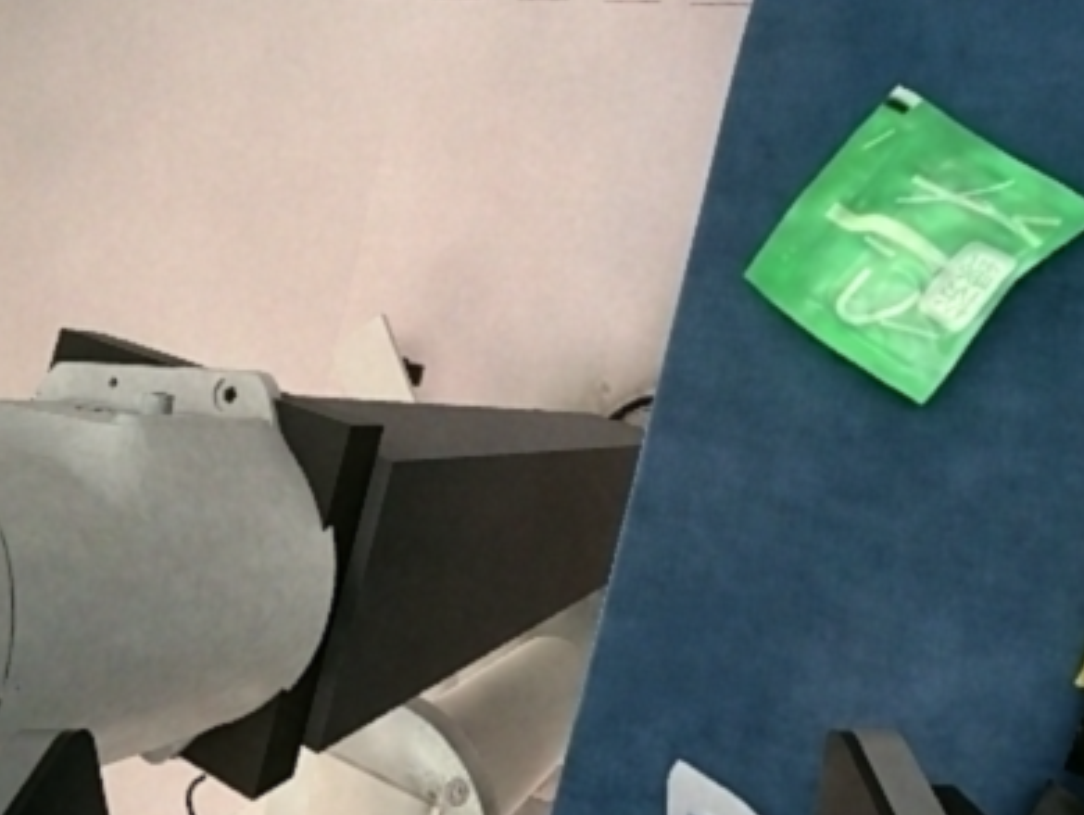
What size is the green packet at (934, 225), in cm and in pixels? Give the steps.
True span ≈ 9.6 cm
Endpoints: (828, 346), (1001, 150)
Span in pixels = sqrt((1001 - 828)^2 + (346 - 150)^2) = 261 px
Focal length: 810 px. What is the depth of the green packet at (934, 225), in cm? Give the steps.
Distance = focal length * true span / span in pixels = 810 * 9.6 / 261 = 29.8 cm
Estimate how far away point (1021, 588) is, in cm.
28.0
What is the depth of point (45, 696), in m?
0.257
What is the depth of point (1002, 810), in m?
0.272
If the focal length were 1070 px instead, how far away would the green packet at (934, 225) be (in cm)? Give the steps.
Distance = focal length * true span / span in pixels = 1070 * 9.6 / 261 = 39.4 cm
